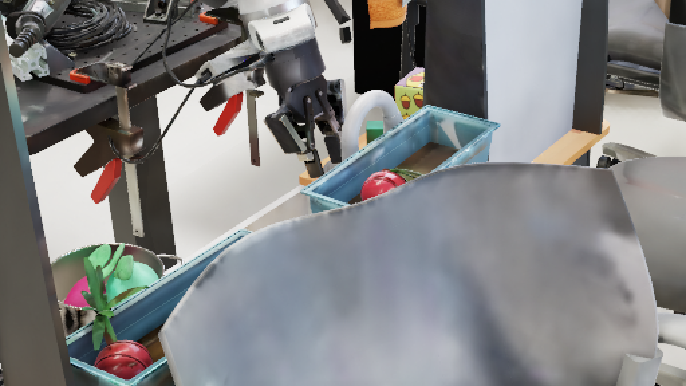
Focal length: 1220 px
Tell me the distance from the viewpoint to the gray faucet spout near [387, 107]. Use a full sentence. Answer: In this image, the depth of the gray faucet spout near [387, 107] is roughly 1.42 m.
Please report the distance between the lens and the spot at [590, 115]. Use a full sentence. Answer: The distance between the lens and the spot at [590, 115] is 1.78 m.
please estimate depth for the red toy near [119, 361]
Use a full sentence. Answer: Relative to the camera, the red toy near [119, 361] sits at a depth of 1.04 m.
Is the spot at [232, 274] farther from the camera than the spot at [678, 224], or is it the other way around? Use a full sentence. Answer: Out of the spot at [232, 274] and the spot at [678, 224], the one further from the camera is the spot at [678, 224].
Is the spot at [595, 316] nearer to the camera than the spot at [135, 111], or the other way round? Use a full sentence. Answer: Comparing the spot at [135, 111] and the spot at [595, 316], the smaller distance from the camera belongs to the spot at [595, 316].
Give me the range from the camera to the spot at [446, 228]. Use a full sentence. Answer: Looking through the camera, the spot at [446, 228] is about 1.19 m away.
